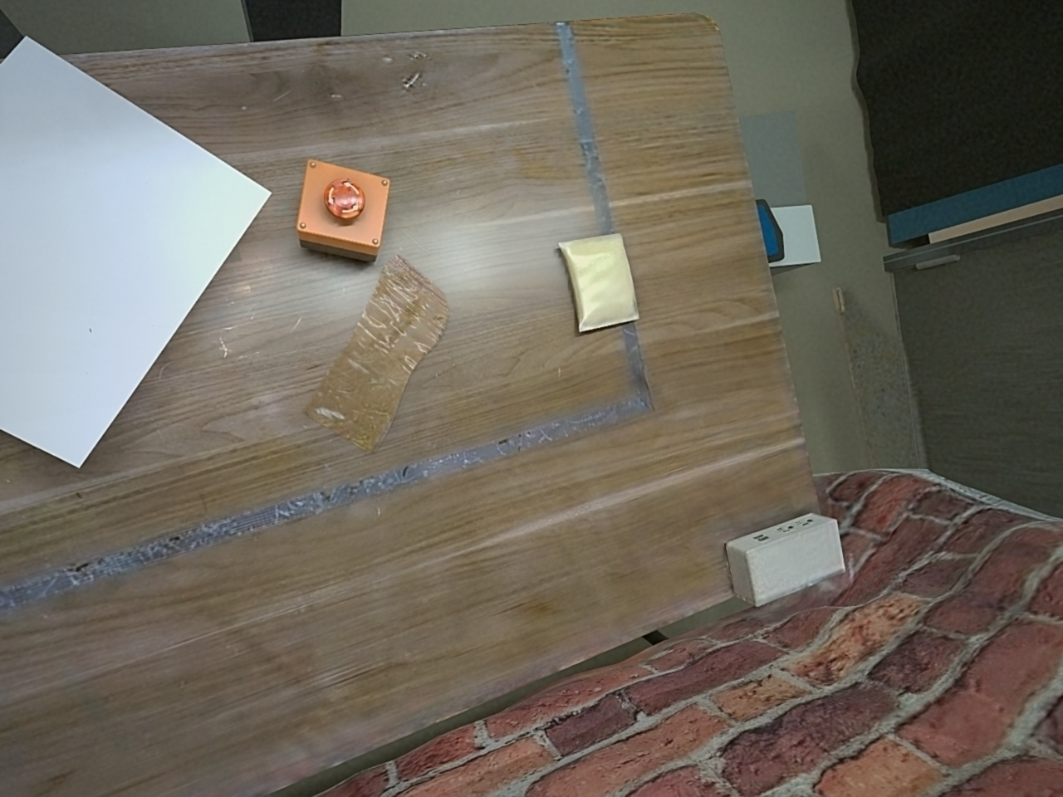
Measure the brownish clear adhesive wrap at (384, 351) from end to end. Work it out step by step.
True size ≈ 19.1 cm
Endpoints: (338, 434), (426, 277)
Size in pixels = √((426 − 338)² + (434 − 277)²) = 180 px
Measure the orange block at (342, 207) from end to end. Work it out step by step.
True size ≈ 8.8 cm
Endpoints: (333, 253), (350, 169)
Size in pixels = √((350 − 333)² + (253 − 169)²) = 86 px
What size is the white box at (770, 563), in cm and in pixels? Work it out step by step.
True size ≈ 14.6 cm
Endpoints: (731, 578), (840, 539)
Size in pixels = √((840 − 731)² + (578 − 539)²) = 116 px
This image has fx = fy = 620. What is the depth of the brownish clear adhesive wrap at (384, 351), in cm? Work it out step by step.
Distance from the camera = focal length × true size / size in pixels = 620 × 19.1 / 180 = 65.8 cm
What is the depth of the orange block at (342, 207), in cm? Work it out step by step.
Distance from the camera = focal length × true size / size in pixels = 620 × 8.8 / 86 = 63.4 cm
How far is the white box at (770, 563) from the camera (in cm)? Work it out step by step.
Distance from the camera = focal length × true size / size in pixels = 620 × 14.6 / 116 = 78.0 cm
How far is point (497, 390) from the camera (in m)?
0.698
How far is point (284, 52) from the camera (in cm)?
63.5
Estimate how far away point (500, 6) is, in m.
1.610
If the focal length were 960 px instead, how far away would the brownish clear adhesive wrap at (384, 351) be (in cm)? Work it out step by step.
Distance from the camera = focal length × true size / size in pixels = 960 × 19.1 / 180 = 101.9 cm
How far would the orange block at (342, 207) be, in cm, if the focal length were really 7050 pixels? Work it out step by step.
Distance from the camera = focal length × true size / size in pixels = 7050 × 8.8 / 86 = 721.4 cm
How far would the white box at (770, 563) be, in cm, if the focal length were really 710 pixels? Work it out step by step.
Distance from the camera = focal length × true size / size in pixels = 710 × 14.6 / 116 = 89.4 cm
